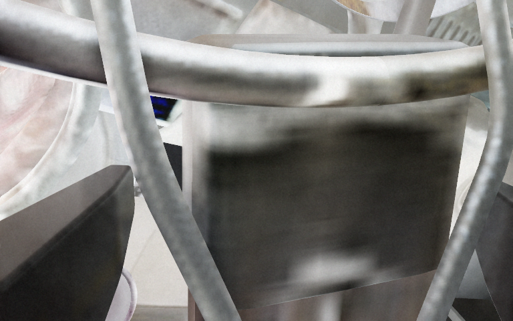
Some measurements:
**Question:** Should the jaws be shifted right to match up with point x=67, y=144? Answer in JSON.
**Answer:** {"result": false}

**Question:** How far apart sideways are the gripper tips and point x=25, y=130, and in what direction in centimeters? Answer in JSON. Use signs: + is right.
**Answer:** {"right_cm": -10.2}

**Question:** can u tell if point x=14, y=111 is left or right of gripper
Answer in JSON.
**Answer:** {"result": "left"}

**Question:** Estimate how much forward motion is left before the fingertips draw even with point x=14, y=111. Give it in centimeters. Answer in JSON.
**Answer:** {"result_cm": 9.4}

